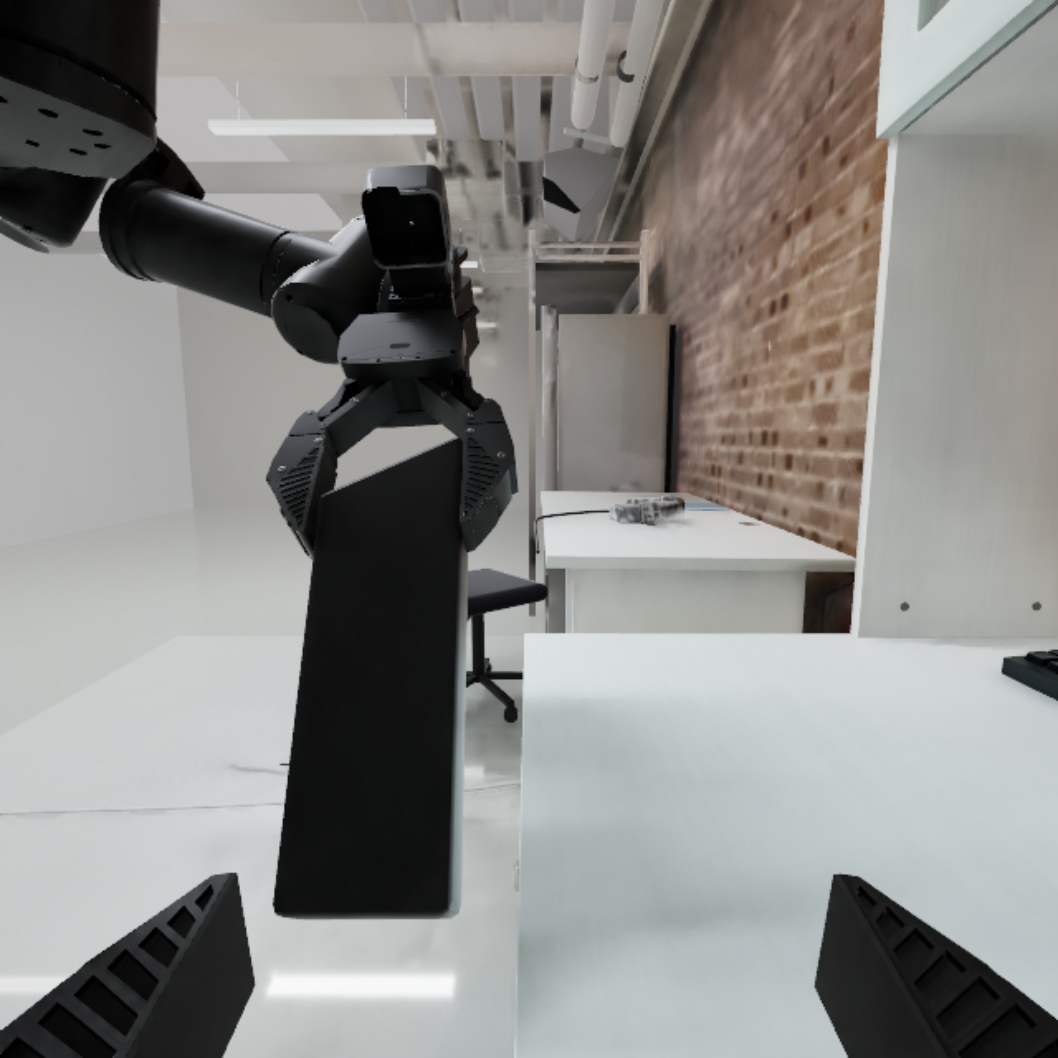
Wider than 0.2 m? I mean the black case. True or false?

False

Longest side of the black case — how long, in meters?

0.2 m

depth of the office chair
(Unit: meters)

2.1 m

